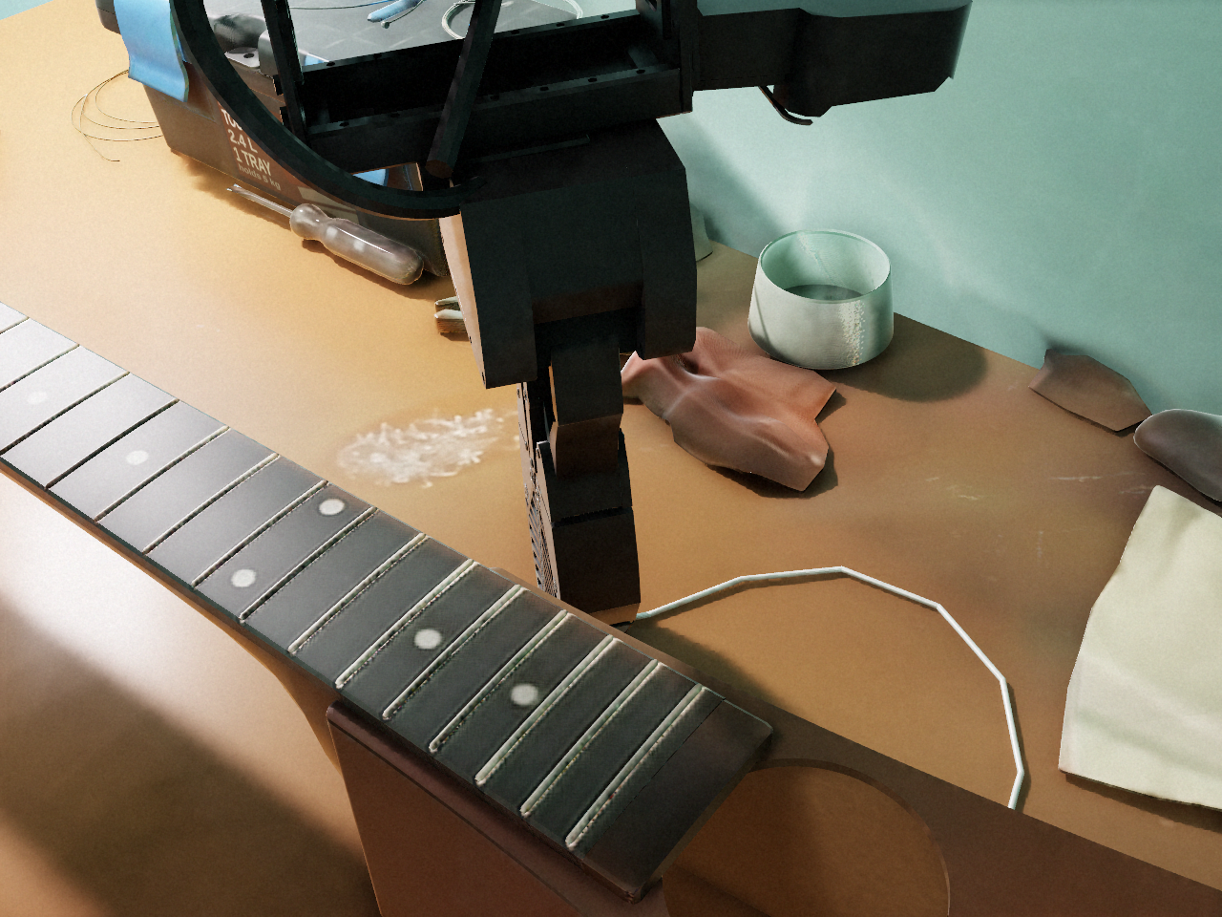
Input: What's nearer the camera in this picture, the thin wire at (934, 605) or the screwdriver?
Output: The thin wire.
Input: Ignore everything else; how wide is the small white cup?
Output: Around 58 millimetres.
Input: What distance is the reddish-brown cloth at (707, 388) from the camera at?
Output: Around 542 millimetres.
